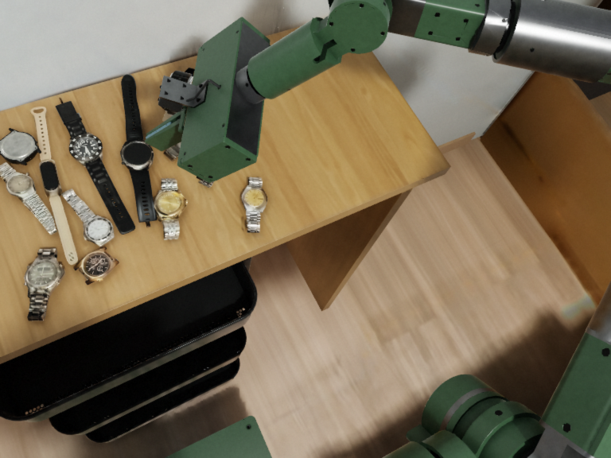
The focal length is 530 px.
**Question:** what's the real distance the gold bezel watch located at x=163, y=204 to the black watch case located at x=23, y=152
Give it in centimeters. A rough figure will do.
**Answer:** About 21 cm.

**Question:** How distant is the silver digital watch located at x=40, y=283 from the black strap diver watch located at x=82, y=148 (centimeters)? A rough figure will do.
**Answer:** About 21 cm.

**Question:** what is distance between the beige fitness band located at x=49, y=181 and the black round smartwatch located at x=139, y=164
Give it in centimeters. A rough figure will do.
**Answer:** About 12 cm.

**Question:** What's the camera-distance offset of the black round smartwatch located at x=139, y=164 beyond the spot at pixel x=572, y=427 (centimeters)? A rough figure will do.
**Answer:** About 34 cm.

